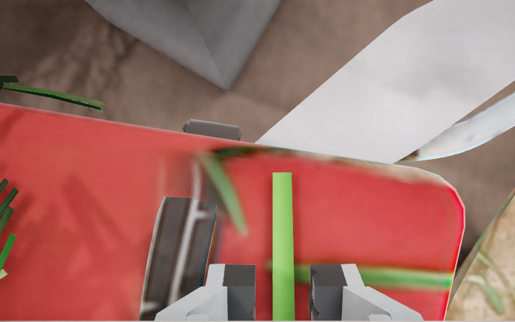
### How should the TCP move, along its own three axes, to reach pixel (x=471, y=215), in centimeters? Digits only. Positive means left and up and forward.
-21.0, -11.6, 35.6

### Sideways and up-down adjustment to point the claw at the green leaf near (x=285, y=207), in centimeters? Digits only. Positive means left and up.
-0.2, 2.3

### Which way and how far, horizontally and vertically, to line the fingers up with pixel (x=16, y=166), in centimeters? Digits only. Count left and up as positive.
8.9, 3.5

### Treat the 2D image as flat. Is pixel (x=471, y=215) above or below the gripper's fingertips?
Above.

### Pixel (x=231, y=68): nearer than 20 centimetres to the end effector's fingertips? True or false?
False.

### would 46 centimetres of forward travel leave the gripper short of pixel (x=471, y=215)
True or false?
False.

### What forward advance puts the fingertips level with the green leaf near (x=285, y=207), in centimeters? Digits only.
0.9

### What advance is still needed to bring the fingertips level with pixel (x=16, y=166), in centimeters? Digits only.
1.6

